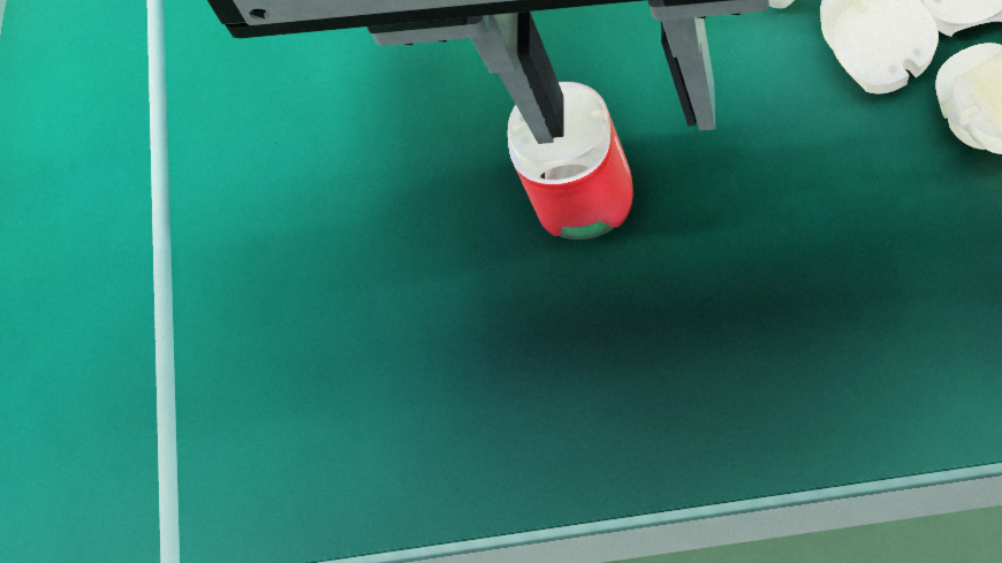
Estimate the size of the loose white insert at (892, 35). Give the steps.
Physical span ≈ 2.8 cm
Edges: (845, 69), (928, 10)
Span in pixels = √((928 - 845)² + (69 - 10)²) = 102 px
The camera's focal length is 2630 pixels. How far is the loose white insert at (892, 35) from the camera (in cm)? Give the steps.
Depth = focal length × physical span / span in pixels = 2630 × 2.8 / 102 = 72.2 cm
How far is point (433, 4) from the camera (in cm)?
58.6
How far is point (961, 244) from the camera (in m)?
0.690
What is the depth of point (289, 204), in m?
0.734
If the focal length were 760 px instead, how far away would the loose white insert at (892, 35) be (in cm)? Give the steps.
Depth = focal length × physical span / span in pixels = 760 × 2.8 / 102 = 20.9 cm
